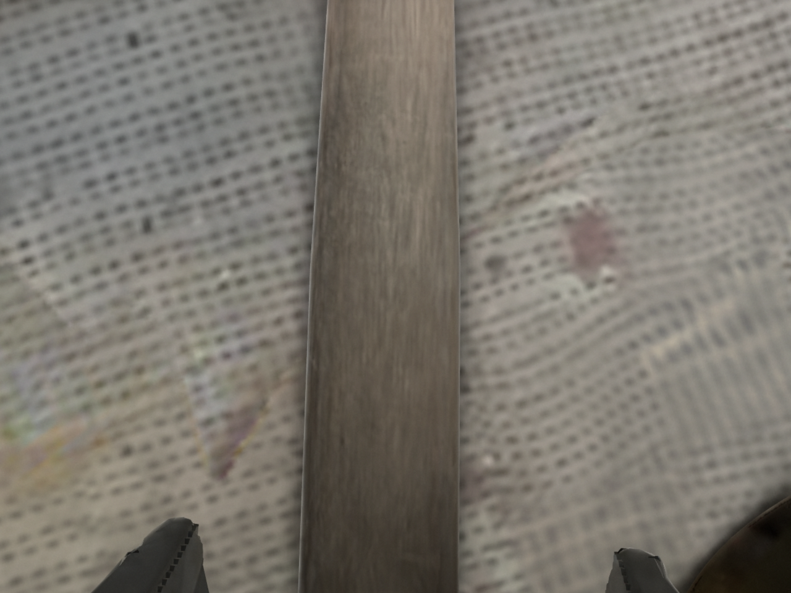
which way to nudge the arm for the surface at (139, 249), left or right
left

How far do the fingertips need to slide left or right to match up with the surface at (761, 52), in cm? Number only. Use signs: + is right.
8.6

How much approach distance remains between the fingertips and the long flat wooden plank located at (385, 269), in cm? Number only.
7.3

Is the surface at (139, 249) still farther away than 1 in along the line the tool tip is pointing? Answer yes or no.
Yes.

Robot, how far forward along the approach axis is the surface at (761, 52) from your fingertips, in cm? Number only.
15.0

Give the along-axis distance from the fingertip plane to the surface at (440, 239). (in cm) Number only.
7.9

